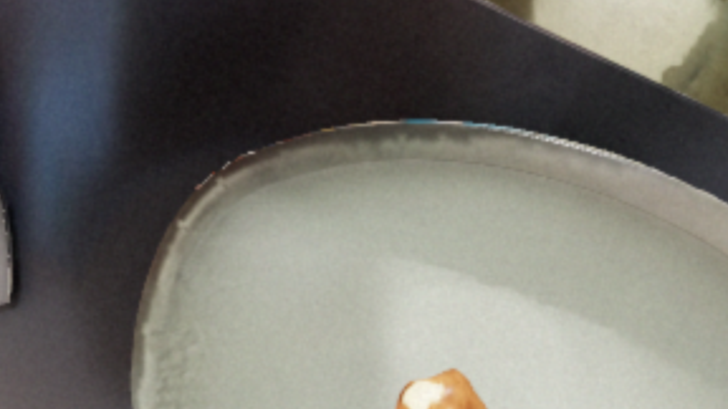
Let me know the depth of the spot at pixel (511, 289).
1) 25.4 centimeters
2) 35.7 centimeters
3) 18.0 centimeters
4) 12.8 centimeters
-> 4)
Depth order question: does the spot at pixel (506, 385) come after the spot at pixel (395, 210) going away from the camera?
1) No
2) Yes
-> 2)
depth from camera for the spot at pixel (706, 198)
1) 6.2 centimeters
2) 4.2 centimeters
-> 1)
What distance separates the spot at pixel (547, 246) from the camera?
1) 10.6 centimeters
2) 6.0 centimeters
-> 1)
